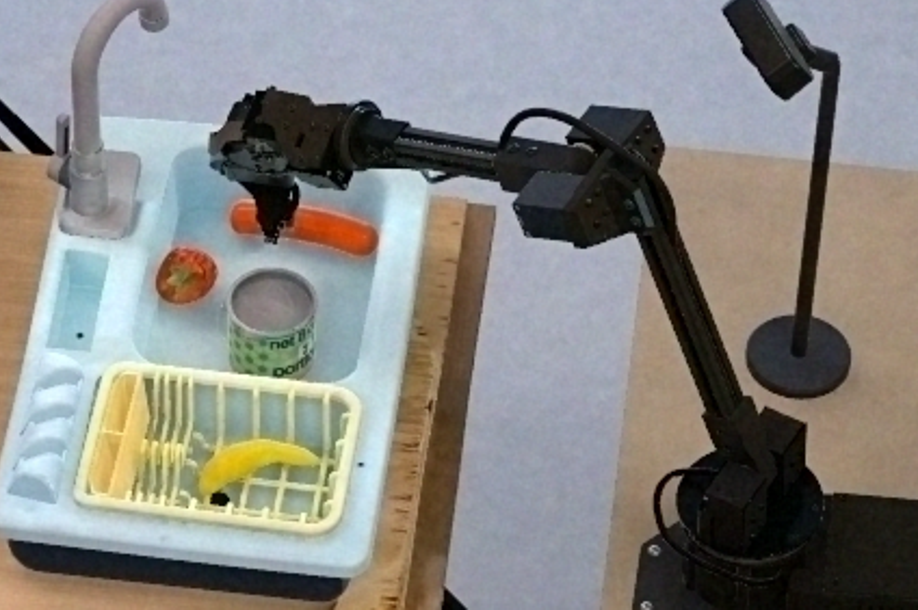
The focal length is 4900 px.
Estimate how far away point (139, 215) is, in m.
3.47
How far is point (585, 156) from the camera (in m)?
3.17
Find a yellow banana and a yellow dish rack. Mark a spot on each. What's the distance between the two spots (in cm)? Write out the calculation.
Yellow banana: at (247, 453), depth: about 334.8 cm
Yellow dish rack: at (126, 388), depth: about 336.7 cm
Gap across the image: about 9.5 cm
Depth gap = 336.7 - 334.8 = 1.9 cm
Straight-line distance = sqrt(gap across the image^2 + depth gap^2) = sqrt(9.5^2 + 1.9^2) = 9.7 cm
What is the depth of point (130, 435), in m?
3.33
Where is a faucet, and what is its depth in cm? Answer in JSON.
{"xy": [122, 171], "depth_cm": 348.8}
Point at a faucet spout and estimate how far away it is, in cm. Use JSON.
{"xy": [83, 174], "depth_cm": 343.0}
